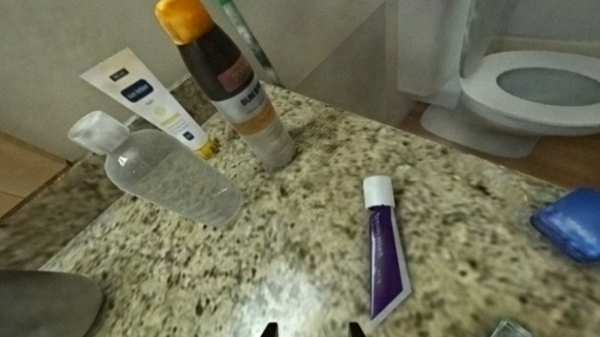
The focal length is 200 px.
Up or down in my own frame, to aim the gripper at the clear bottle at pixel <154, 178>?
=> Up.
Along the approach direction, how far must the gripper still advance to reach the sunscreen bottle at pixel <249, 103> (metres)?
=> 0.140 metres.
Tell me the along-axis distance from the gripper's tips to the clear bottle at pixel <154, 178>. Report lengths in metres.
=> 0.091 metres.
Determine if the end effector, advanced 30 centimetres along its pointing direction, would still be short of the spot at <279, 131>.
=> No.
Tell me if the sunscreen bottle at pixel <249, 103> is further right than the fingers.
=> No.
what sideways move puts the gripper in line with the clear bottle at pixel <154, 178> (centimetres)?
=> Left: 13.3 centimetres.
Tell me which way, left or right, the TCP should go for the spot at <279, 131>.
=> Left.
